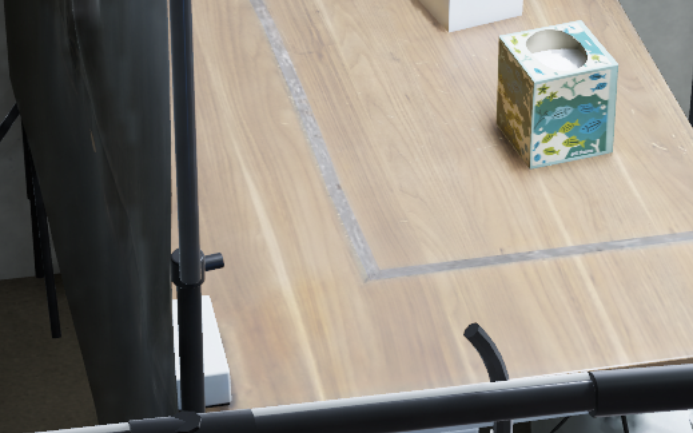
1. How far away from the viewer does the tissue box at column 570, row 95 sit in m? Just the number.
3.28
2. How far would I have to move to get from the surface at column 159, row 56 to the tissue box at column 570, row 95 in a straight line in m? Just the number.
0.79
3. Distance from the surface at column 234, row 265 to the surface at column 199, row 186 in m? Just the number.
0.17
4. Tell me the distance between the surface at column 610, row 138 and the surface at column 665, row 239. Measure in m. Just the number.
0.19
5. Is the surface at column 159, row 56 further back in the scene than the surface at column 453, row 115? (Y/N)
N
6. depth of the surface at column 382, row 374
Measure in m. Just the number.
2.99
